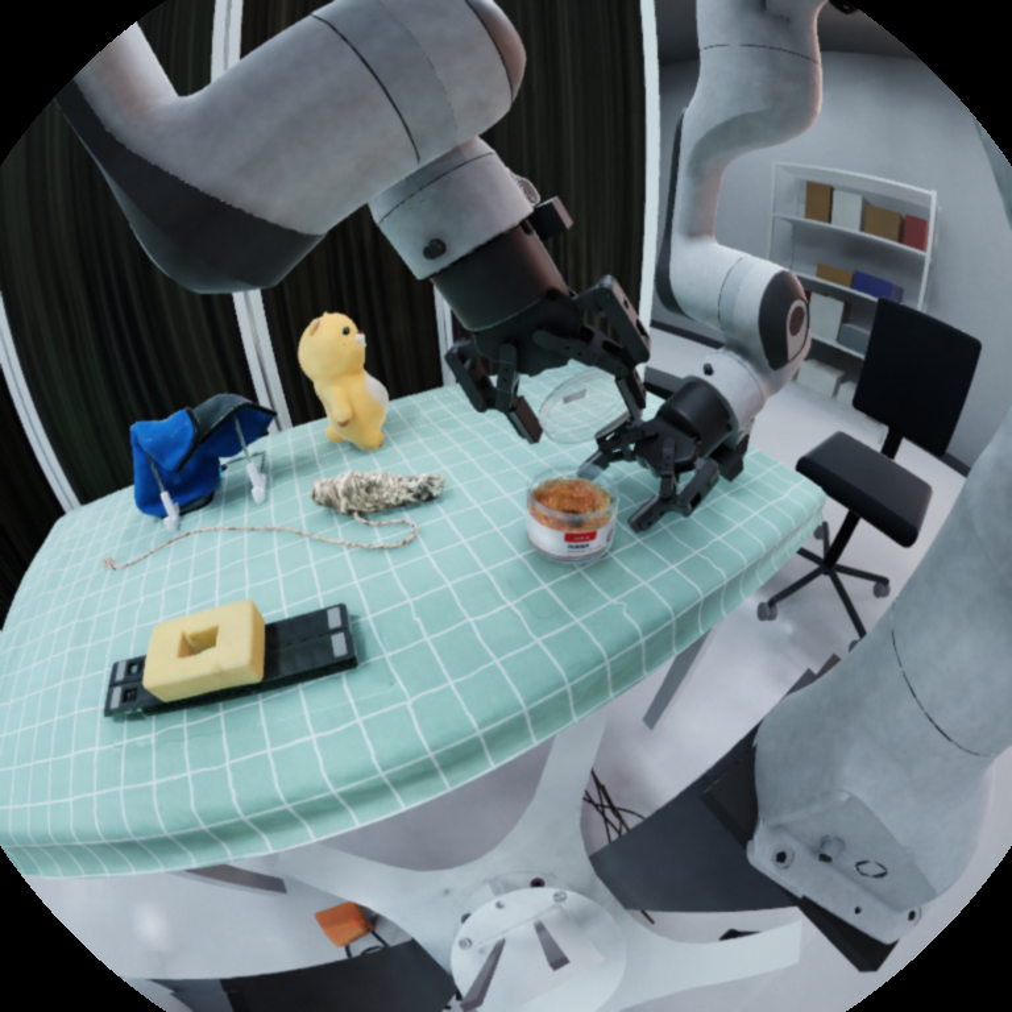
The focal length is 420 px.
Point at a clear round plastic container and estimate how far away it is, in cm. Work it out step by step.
Position in the image: (588, 502)
Opposite edges: (525, 510), (616, 514)
Apparent span = √((616 − 525)² + (514 − 510)²) = 91 px
True span ≈ 8.4 cm
Distance = focal length × true span / apparent span = 420 × 8.4 / 91 = 38.8 cm
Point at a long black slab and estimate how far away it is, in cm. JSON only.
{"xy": [314, 648], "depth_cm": 29.6}
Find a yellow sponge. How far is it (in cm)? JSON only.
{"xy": [231, 645], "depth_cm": 26.0}
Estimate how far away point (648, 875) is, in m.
0.360
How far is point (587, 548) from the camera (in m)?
0.378
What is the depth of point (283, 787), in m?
0.217
